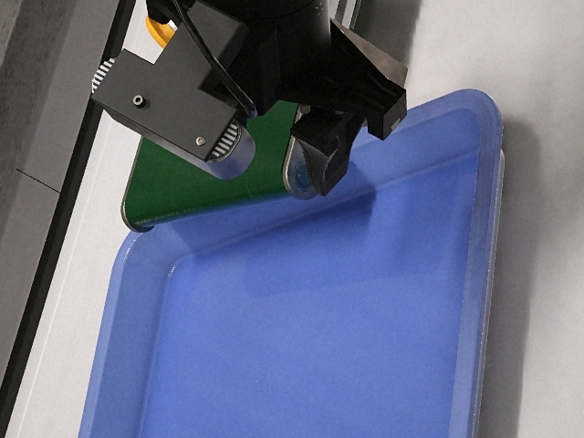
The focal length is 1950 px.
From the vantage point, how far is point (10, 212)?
4.418 feet

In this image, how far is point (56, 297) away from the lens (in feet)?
4.373

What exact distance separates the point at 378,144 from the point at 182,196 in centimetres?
12.7

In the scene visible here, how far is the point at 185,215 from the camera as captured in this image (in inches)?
45.54

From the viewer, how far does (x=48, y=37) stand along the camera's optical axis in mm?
1365

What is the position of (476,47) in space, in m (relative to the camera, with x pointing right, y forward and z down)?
(0.106, 1.117, -0.098)

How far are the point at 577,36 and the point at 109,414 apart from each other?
0.366 meters

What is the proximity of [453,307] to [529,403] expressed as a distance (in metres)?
0.086

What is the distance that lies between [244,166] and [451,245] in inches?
7.94

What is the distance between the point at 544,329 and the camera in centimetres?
98.0

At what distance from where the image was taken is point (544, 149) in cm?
103.8

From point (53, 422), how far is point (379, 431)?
314 millimetres

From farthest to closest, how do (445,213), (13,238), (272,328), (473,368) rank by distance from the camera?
(13,238) > (272,328) > (445,213) > (473,368)

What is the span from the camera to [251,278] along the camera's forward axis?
1.175 m

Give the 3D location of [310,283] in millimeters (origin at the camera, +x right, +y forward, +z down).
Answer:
(11, 1130, 37)

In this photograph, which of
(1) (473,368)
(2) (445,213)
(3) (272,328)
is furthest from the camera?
(3) (272,328)

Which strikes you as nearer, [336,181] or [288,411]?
[336,181]

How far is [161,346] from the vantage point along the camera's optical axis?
1214mm

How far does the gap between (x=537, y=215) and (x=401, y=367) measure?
0.357 ft

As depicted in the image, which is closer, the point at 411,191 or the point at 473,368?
the point at 473,368

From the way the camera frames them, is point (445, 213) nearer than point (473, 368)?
No

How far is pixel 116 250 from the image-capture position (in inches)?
51.43

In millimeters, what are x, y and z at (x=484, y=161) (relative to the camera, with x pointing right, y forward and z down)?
(100, 1016, -30)
